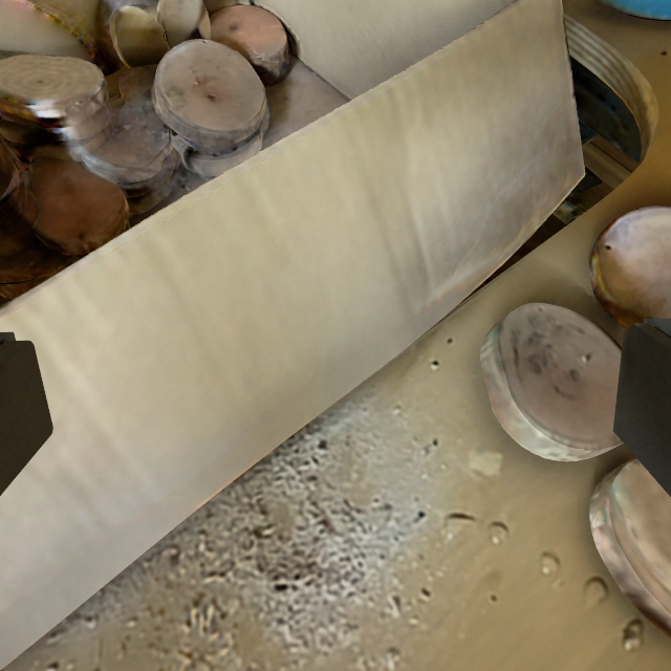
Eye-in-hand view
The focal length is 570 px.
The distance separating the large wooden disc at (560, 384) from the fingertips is 0.162 m.
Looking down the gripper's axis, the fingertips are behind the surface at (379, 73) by 0.339 m.
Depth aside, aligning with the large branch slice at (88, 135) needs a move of 0.137 m left and 0.018 m up.
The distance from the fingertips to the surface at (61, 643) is 0.176 m.
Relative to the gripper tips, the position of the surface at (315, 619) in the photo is lower.
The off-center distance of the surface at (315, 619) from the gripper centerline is 0.005 m left.
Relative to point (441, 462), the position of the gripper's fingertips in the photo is higher.
